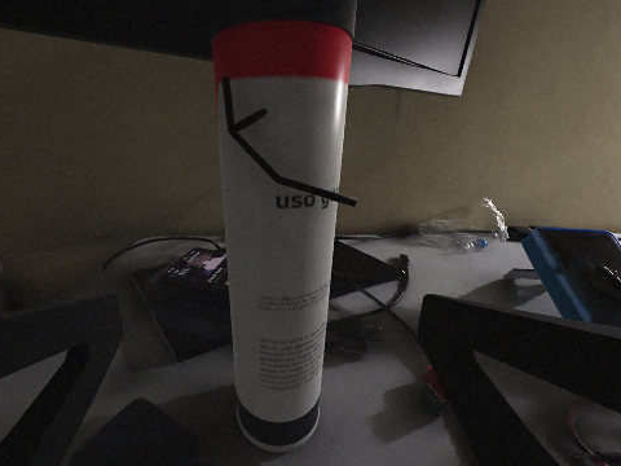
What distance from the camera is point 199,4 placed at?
0.411 ft

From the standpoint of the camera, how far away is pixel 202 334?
0.709ft

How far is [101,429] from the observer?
0.123m

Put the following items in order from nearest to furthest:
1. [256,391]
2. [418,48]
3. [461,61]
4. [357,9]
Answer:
[256,391] < [357,9] < [418,48] < [461,61]

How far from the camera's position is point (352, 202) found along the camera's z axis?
83mm

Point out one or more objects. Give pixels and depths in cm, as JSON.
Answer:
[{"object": "clear plastic bag", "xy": [476, 231], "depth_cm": 45.9}]

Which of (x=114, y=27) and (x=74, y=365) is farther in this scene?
(x=114, y=27)

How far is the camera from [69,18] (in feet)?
0.299

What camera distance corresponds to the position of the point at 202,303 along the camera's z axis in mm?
254

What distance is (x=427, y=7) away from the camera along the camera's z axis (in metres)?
0.275

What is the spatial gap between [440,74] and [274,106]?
0.318 meters

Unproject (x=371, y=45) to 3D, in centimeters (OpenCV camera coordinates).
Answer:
(4.6, -15.2, 23.4)

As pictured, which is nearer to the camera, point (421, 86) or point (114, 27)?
point (114, 27)

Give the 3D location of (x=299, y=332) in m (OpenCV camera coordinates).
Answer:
(-0.007, 0.046, 0.126)

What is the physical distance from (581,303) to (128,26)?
360 mm

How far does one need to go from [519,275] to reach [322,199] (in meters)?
0.334

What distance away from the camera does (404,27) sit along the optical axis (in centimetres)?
25.8

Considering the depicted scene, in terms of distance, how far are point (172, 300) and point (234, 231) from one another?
19.1cm
